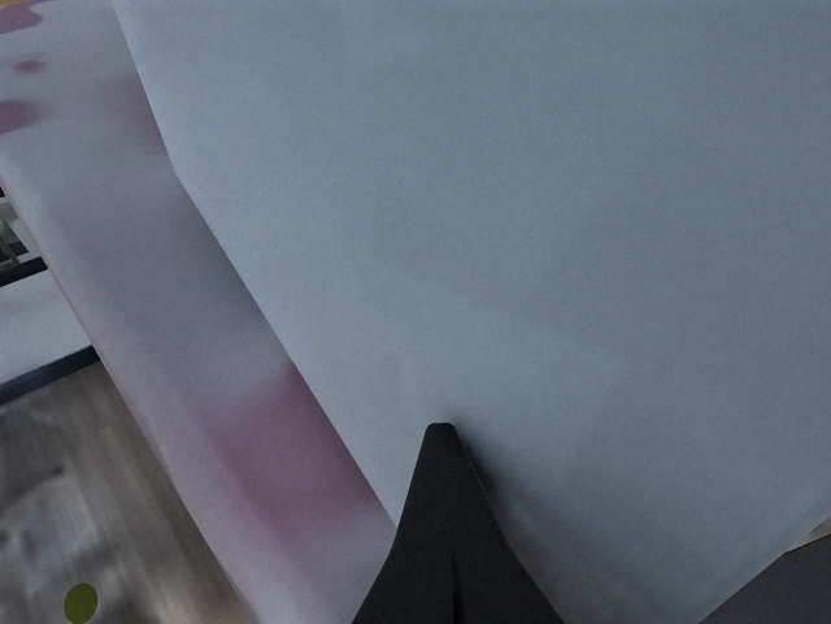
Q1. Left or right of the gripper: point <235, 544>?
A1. Left.

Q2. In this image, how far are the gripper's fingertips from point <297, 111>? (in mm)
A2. 70mm.

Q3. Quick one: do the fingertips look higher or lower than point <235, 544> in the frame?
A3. Higher.

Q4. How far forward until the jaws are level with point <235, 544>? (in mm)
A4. 51mm.

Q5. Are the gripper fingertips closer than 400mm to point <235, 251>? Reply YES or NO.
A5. YES.

